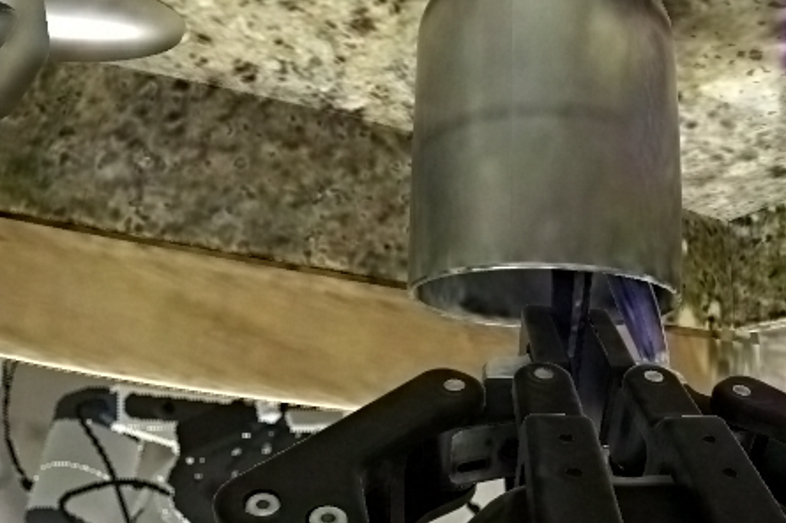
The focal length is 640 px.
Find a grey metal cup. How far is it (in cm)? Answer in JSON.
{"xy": [539, 75], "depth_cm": 15.8}
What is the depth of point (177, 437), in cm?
25.8
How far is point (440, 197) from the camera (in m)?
0.17
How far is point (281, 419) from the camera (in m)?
0.28
